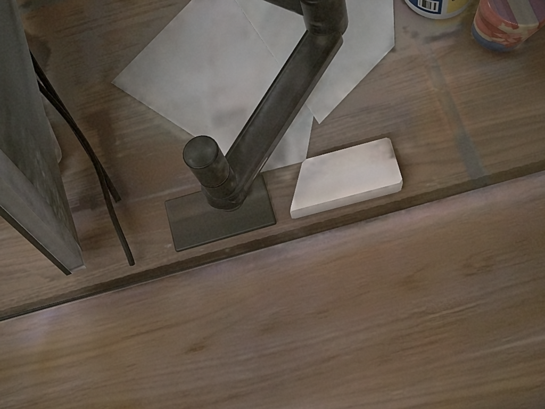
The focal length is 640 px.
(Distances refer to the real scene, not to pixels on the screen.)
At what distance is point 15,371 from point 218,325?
234mm

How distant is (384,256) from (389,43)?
1.006ft

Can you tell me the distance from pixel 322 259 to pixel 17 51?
37.8cm

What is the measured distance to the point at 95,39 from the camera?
0.906 meters

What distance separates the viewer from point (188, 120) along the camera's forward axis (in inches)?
33.48

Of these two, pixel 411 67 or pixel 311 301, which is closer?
pixel 311 301

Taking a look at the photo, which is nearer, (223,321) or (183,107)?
(223,321)

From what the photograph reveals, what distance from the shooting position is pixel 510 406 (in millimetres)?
655

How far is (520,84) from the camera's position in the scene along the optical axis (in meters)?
0.819

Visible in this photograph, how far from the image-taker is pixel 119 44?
900mm

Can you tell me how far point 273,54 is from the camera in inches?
34.05

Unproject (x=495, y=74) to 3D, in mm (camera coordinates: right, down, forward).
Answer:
(286, -166, 827)

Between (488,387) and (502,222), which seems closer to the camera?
(488,387)

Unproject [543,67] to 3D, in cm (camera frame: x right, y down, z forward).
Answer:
(34.6, -17.5, 82.3)

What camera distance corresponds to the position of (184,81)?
0.869m

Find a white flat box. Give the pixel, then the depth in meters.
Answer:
(347,179), 0.768 meters

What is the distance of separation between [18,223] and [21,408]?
247 mm

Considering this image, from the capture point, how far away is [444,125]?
2.667 ft
